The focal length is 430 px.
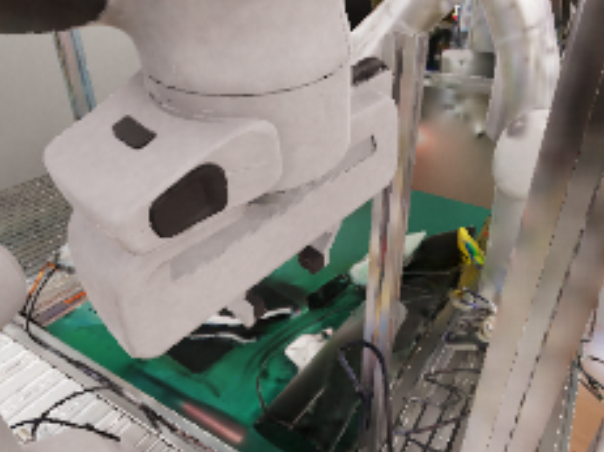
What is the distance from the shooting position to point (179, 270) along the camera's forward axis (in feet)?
0.665

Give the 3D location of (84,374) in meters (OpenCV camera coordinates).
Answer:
(-0.348, 0.249, 0.768)

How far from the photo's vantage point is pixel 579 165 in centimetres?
12.8

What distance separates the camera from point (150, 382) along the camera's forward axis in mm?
793

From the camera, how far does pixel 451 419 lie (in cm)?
66.4

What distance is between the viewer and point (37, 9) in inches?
5.96

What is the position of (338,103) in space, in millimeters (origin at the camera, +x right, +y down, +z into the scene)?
(18, -51, 179)

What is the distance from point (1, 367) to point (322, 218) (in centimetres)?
79.0

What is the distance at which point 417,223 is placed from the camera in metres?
1.203

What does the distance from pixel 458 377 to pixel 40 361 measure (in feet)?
2.415

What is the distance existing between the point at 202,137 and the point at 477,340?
2.526 feet

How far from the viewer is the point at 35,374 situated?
77.5 cm

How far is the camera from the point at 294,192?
208mm

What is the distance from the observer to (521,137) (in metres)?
0.659

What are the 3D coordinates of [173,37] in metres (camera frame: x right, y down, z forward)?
(-0.040, -0.063, 0.152)
